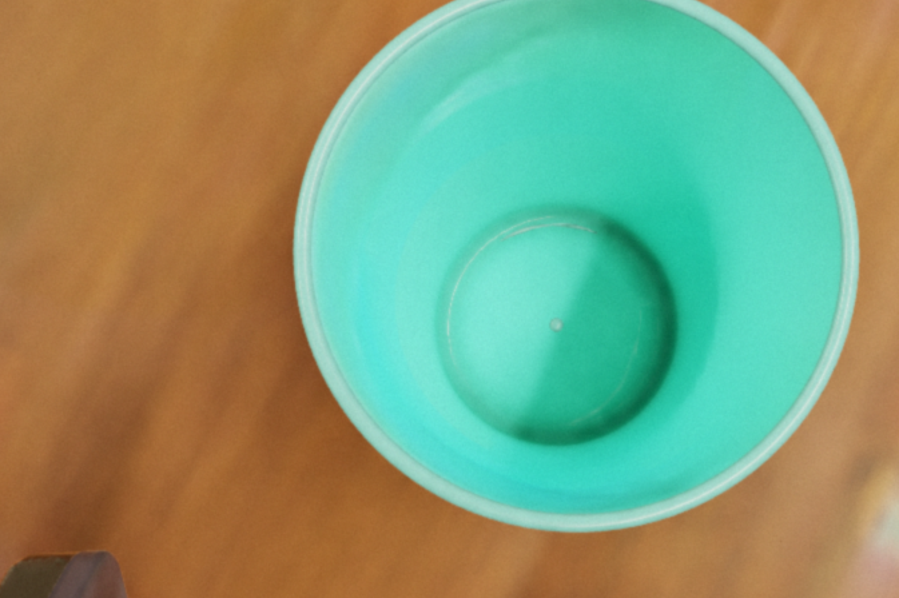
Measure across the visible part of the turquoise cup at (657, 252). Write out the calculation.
Real span ≈ 5.0 cm
Opposite edges: (293, 252), (858, 252)
Apparent span = 858 - 293 = 565 px
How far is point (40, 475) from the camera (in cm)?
15.6
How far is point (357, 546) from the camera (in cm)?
15.5
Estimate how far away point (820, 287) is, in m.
0.096
